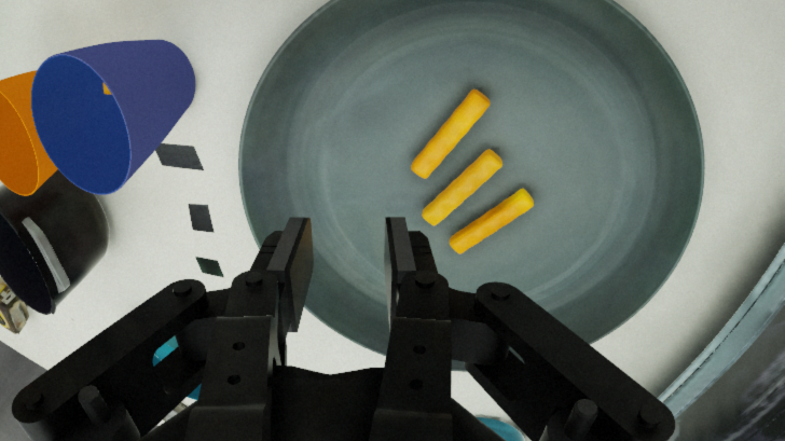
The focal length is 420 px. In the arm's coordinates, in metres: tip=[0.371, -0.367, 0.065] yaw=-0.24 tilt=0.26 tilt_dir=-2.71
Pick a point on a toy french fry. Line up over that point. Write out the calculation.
Toy french fry: at (501, 219)
Spot straight below the gripper: (392, 136)
Gap right in the picture ≈ 0.063 m
Gap up in the picture ≈ -0.039 m
Picture right, in the arm's axes = (cos(yaw), sin(yaw)) = (cos(-0.24), sin(-0.24)) = (0.971, -0.238)
Picture up, in the arm's axes = (-sin(yaw), cos(yaw)) = (0.238, 0.971)
Move = gap right · picture right + gap up · picture up = 0.063 · (0.971, -0.238) + (-0.039) · (0.238, 0.971) = (0.052, -0.053) m
New position = tip + move = (0.371, -0.367) + (0.052, -0.053) = (0.423, -0.420) m
Length of the move = √(0.052² + (-0.053)²) = 0.074 m
Lined up already (within 0.02 m)? 0.074 ≥ 0.02, so no
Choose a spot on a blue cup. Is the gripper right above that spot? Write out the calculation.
Blue cup: at (73, 138)
Spot straight below the gripper: (392, 136)
Gap right in the picture ≈ -0.178 m
Gap up in the picture ≈ 0.014 m
Picture right, in the arm's axes = (cos(yaw), sin(yaw)) = (cos(-0.24), sin(-0.24)) = (0.971, -0.238)
Picture up, in the arm's axes = (-sin(yaw), cos(yaw)) = (0.238, 0.971)
Move = gap right · picture right + gap up · picture up = -0.178 · (0.971, -0.238) + 0.014 · (0.238, 0.971) = (-0.170, 0.056) m
New position = tip + move = (0.371, -0.367) + (-0.170, 0.056) = (0.201, -0.311) m
Length of the move = √((-0.170)² + 0.056²) = 0.179 m
Lined up (within 0.02 m)? 0.179 ≥ 0.02, so no
